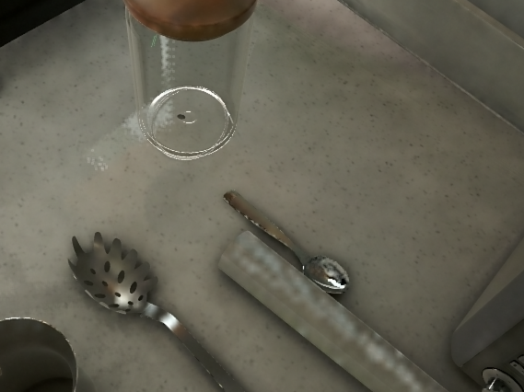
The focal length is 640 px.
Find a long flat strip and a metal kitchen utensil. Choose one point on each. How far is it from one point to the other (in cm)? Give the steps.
Long flat strip: at (322, 328), depth ≈ 57.0 cm
Metal kitchen utensil: at (98, 256), depth ≈ 60.4 cm
Difference in the image plane ≈ 21.7 cm
Depth difference = 60.4 - 57.0 = 3.4 cm
Total distance = √(difference in the image plane² + depth difference²) = √(21.7² + 3.4²) = 22.0 cm
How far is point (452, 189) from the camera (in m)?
0.71
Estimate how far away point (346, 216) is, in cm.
67.3
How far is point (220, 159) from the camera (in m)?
0.69
